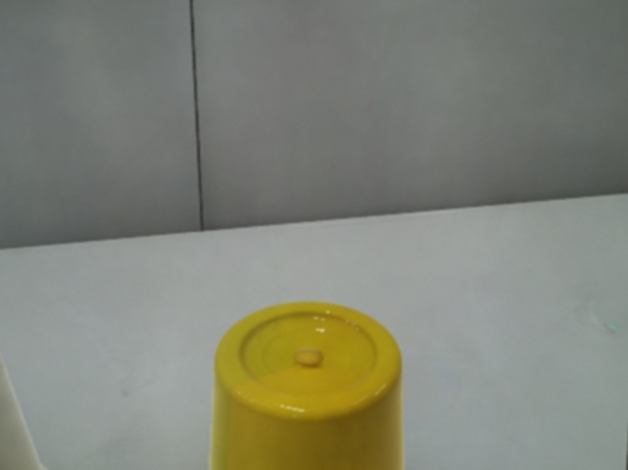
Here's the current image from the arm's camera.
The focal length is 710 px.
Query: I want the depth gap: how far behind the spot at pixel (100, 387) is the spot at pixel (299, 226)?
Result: 13.1 centimetres.
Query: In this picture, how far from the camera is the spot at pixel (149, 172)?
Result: 39.9 centimetres.
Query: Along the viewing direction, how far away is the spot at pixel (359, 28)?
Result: 39.1 centimetres.
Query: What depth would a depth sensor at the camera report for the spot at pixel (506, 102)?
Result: 43.2 centimetres.
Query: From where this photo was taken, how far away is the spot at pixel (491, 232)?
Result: 42.2 centimetres.
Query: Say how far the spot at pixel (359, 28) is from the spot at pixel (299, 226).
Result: 11.9 centimetres.
